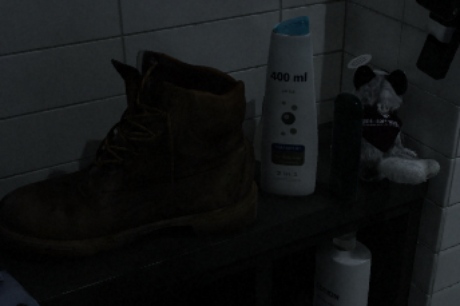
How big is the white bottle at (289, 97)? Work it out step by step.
True size ≈ 22.0 cm
Endpoints: (289, 19), (289, 196)
Size in the image = 196 - 19 = 177 px
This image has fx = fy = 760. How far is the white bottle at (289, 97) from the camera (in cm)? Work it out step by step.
Depth = focal length · true size / size in the image = 760 · 22.0 / 177 = 94.5 cm
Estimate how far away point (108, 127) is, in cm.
96.9
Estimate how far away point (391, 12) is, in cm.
101.7
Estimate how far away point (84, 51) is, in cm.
90.3
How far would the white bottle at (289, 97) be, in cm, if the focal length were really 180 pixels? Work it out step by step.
Depth = focal length · true size / size in the image = 180 · 22.0 / 177 = 22.4 cm
